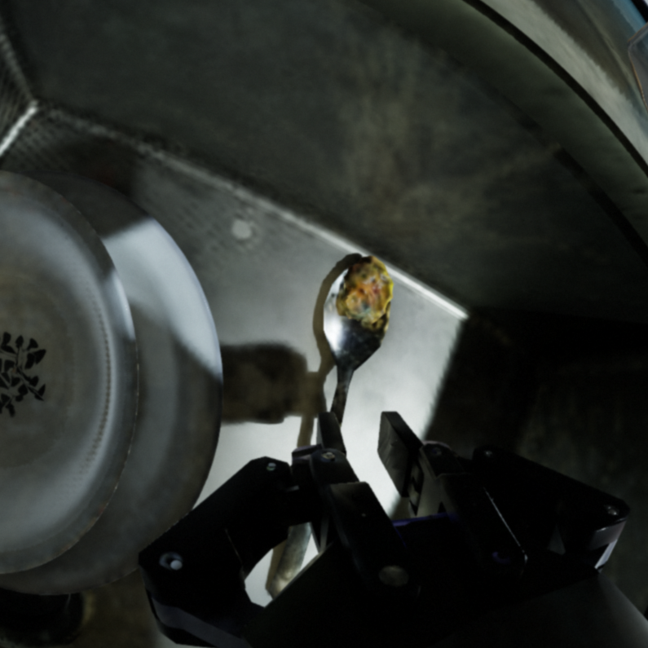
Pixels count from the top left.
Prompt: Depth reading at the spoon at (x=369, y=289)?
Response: About 19.7 centimeters.

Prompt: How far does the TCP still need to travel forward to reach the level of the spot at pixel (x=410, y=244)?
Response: About 4.3 centimeters.

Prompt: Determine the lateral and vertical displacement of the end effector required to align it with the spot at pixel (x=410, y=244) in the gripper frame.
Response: Right 3.5 centimeters, then up 8.3 centimeters.

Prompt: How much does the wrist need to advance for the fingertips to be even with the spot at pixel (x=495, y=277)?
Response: About 2.9 centimeters.

